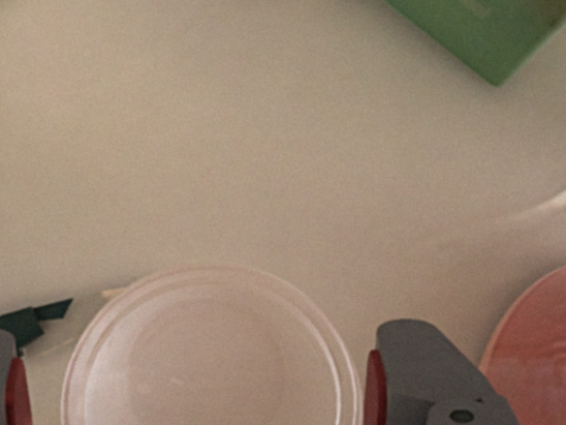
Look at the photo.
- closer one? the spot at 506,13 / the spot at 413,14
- Depth-wise, of the spot at 506,13 and the spot at 413,14, the nearer is the spot at 506,13.
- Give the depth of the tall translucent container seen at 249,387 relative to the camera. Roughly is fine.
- Looking through the camera, the tall translucent container seen at 249,387 is about 13 inches away.
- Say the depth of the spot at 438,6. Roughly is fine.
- The spot at 438,6 appears at a camera distance of 14 inches.
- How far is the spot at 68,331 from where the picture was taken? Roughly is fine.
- Seen from the camera, the spot at 68,331 lies at a depth of 12 inches.
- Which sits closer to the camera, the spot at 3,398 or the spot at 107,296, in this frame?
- Depth-wise, of the spot at 3,398 and the spot at 107,296, the nearer is the spot at 3,398.
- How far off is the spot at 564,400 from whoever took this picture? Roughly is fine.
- The distance from the camera to the spot at 564,400 comes out to 10 inches.
